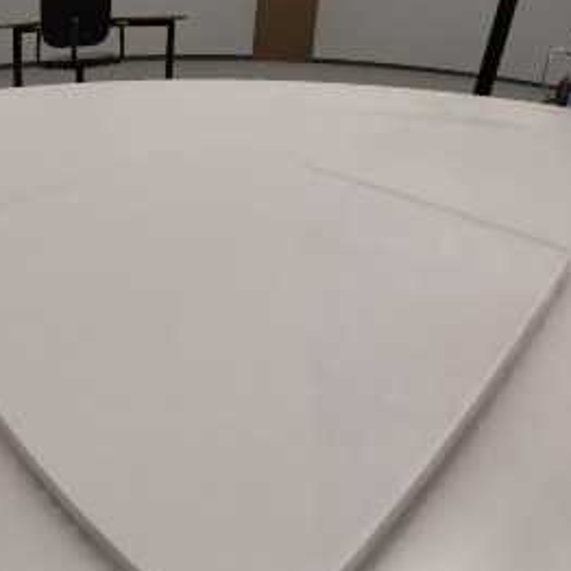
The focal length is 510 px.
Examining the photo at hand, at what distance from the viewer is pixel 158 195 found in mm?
151

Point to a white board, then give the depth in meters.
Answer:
(249, 282), 0.109 meters

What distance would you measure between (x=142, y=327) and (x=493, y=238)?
0.098 m

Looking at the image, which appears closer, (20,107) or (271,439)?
(271,439)

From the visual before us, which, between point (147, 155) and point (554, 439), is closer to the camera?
point (554, 439)

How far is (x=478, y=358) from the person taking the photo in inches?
3.48

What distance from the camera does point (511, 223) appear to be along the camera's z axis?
0.537 feet

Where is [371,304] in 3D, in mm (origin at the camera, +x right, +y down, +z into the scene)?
(18, 4, 104)

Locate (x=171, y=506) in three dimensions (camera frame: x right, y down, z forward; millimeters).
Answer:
(-15, 28, 60)

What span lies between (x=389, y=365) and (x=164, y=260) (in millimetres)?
57

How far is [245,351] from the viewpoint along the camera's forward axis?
0.291 feet

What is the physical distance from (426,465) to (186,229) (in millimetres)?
87

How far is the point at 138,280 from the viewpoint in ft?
0.354

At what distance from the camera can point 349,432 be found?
0.239 feet

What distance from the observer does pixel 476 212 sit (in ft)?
0.558

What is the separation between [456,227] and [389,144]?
116mm

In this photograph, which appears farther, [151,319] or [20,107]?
[20,107]

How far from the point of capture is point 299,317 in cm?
9.9
